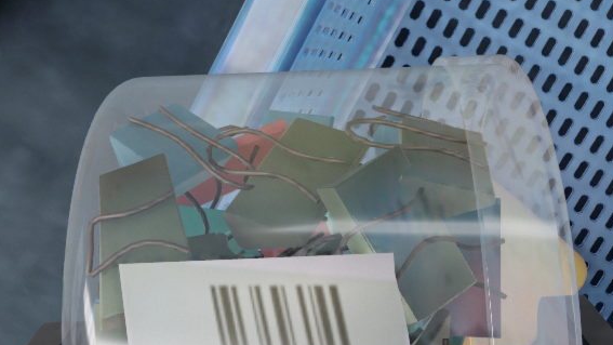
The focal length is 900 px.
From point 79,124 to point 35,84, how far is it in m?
0.02

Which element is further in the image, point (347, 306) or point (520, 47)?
point (520, 47)

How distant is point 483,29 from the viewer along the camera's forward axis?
1.125 feet

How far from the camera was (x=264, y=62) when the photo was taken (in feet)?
0.81

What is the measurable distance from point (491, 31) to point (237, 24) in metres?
0.13

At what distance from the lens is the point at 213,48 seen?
1.137 ft

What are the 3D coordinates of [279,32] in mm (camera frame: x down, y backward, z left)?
(-38, -246, 7)

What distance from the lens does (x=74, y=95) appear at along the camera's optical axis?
1.149 feet

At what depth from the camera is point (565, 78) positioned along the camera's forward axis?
347 mm

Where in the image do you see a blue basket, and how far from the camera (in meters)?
[287,18], 0.245 meters

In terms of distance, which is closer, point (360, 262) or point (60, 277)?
point (360, 262)

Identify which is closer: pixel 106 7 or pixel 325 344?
pixel 325 344

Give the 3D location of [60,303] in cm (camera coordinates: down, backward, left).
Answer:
(5.3, -36.9, 10.0)

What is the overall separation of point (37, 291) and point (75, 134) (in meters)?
0.07

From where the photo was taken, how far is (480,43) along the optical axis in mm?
348

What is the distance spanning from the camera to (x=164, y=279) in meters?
0.13

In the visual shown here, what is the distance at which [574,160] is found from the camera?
355 millimetres

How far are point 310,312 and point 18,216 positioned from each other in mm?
261
